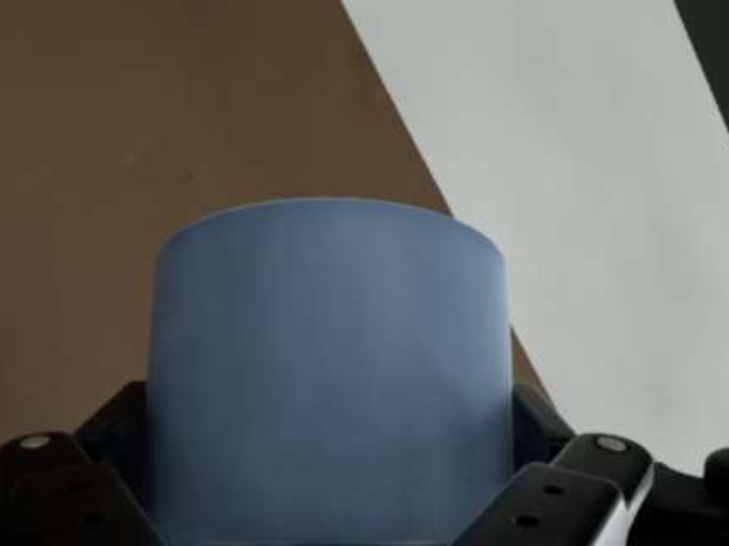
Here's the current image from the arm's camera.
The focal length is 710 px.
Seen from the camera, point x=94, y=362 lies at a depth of 35.5 cm.
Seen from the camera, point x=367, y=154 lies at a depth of 50.9 cm.
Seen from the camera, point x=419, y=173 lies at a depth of 54.2 cm.
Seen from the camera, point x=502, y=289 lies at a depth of 14.3 cm.
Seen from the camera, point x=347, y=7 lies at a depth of 52.5 cm.
